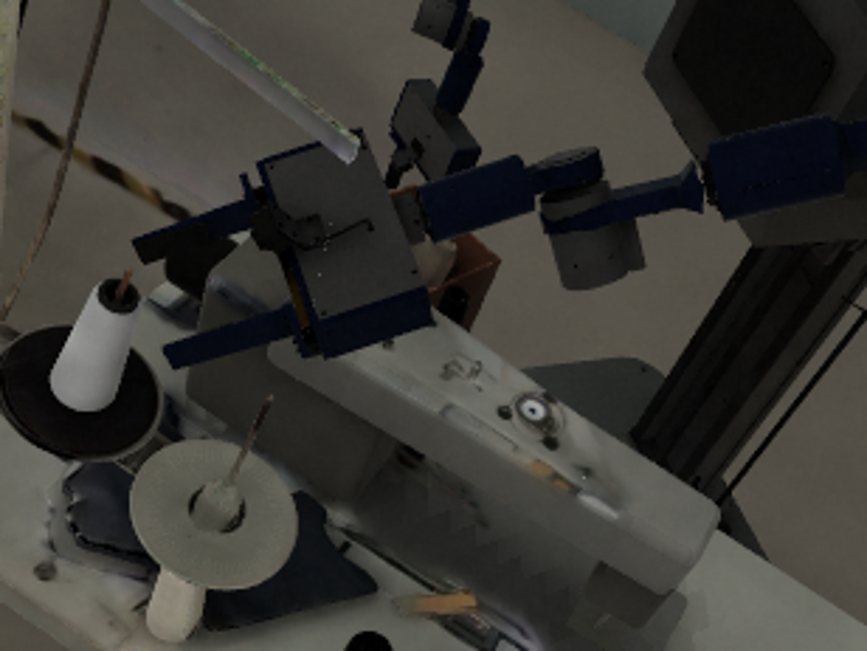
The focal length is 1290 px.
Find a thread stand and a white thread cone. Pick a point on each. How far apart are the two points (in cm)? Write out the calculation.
Thread stand: pixel (249, 525), depth: about 97.0 cm
White thread cone: pixel (102, 345), depth: about 90.6 cm
Offset across the image: about 15.8 cm
Depth offset = 97.0 - 90.6 = 6.4 cm
Straight-line distance = sqrt(offset across the image^2 + depth offset^2) = sqrt(15.8^2 + 6.4^2) = 17.0 cm
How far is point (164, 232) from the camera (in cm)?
92.9
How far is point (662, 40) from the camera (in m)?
1.46
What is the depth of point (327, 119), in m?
0.66
